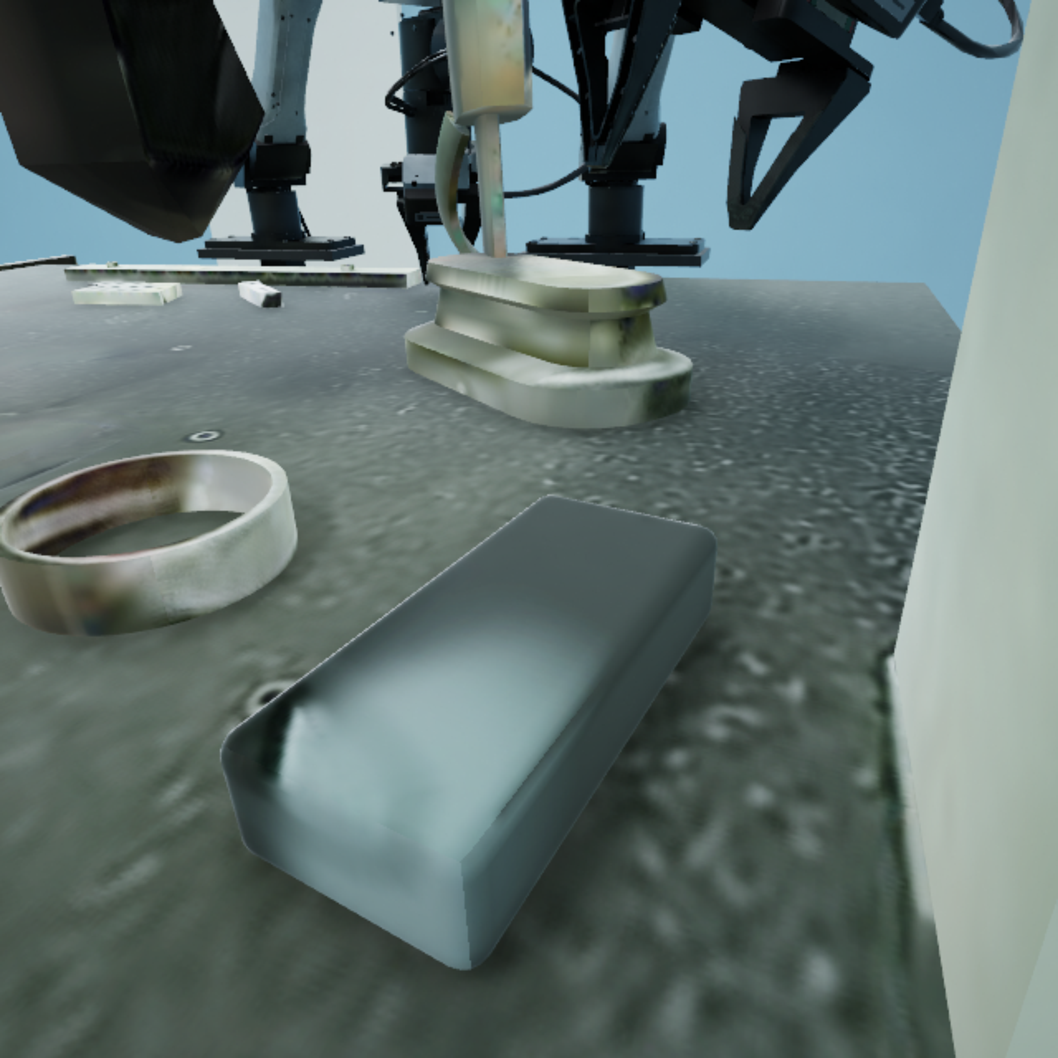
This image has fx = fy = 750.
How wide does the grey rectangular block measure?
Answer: Looks like 55 millimetres.
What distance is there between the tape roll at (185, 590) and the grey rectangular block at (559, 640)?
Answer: Best guess: 116 millimetres.
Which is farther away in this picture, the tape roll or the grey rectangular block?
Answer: Farther: the tape roll
